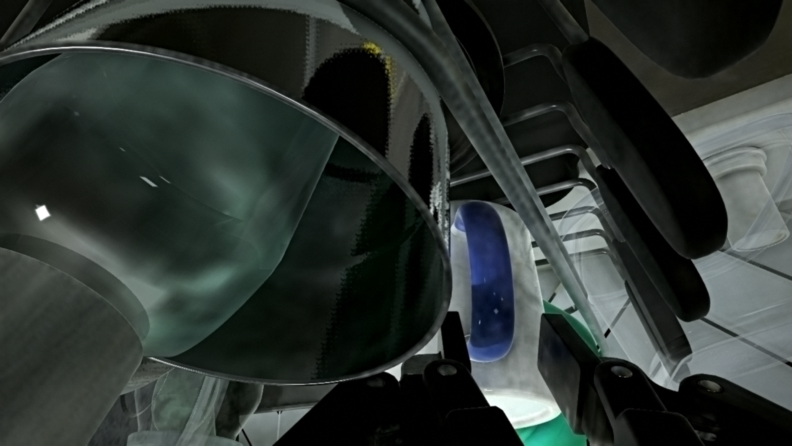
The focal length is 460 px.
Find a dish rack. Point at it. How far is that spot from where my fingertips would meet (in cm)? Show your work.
Where the fingertips would meet: at (495, 337), depth: about 16.4 cm
Dish rack: at (645, 174), depth: about 9.5 cm
Forward = object depth - fingertip depth = 9.5 - 16.4 = -6.9 cm
Right of the fingertips: about 1.6 cm
Down from the fingertips: about -5.0 cm
Total distance = sqrt(forward^2 + right^2 + down^2) = sqrt((-6.9)^2 + 1.6^2 + (-5.0)^2) = 8.7 cm
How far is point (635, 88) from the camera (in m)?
0.093
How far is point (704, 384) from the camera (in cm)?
11.0
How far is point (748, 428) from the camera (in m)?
0.100
